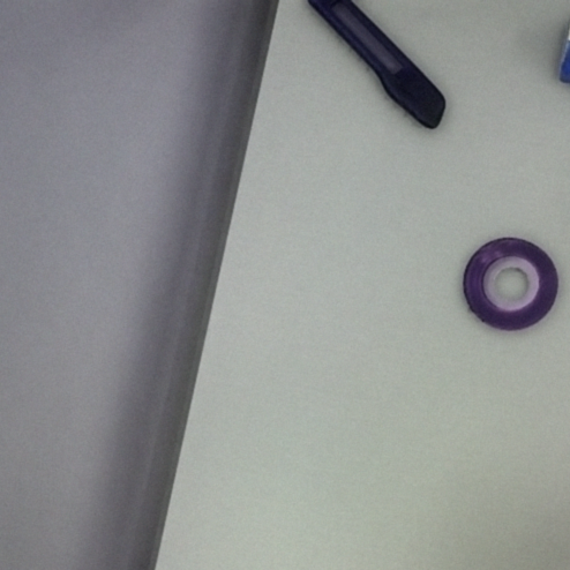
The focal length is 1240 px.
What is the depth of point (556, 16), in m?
0.951
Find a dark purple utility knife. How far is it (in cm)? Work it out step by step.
Pixel: (343, 14)
Edges: (369, 66), (393, 42)
Span in pixels = √((393 − 369)² + (66 − 42)²) = 34 px
Real span ≈ 2.6 cm
Depth = focal length × real span ÷ span in pixels = 1240 × 2.6 ÷ 34 = 94.8 cm
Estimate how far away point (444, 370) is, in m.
0.915
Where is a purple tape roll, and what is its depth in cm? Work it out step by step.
Pixel: (480, 302)
Edges: (467, 263), (552, 305)
Span in pixels = √((552 − 467)² + (305 − 263)²) = 95 px
Real span ≈ 7.0 cm
Depth = focal length × real span ÷ span in pixels = 1240 × 7.0 ÷ 95 = 91.4 cm
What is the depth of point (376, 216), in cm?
94.6
